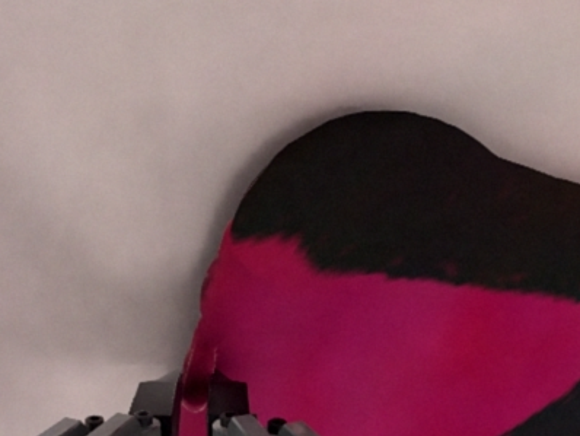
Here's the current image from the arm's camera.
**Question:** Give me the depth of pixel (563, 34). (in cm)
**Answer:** 17.1 cm

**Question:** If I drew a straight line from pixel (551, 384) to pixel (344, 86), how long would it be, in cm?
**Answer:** 17.2 cm

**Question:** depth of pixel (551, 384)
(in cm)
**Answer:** 22.3 cm

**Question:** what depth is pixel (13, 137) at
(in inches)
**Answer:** 6.5 in

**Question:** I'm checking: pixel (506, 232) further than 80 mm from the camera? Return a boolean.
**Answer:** True

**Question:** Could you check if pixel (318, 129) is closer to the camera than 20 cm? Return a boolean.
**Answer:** True

